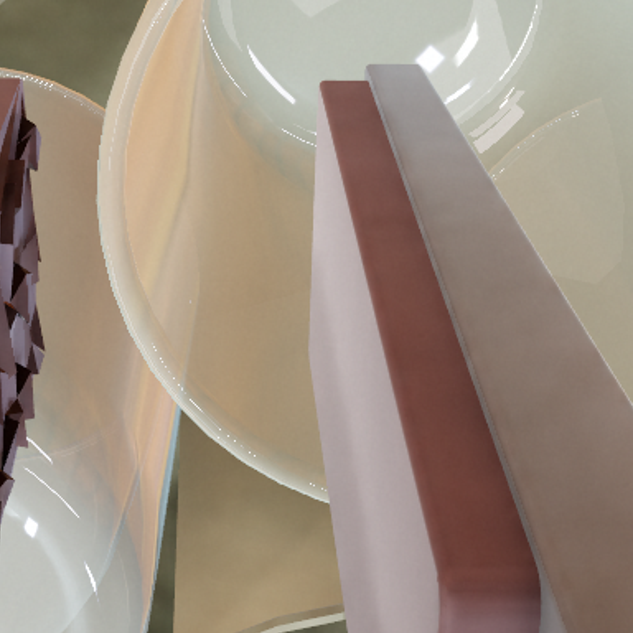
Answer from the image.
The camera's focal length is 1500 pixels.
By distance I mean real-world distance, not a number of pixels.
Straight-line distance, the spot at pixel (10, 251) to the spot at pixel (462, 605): 4.6 centimetres.
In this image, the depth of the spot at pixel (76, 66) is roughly 16.0 centimetres.
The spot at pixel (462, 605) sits 4.5 centimetres from the camera.
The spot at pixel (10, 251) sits 8.4 centimetres from the camera.
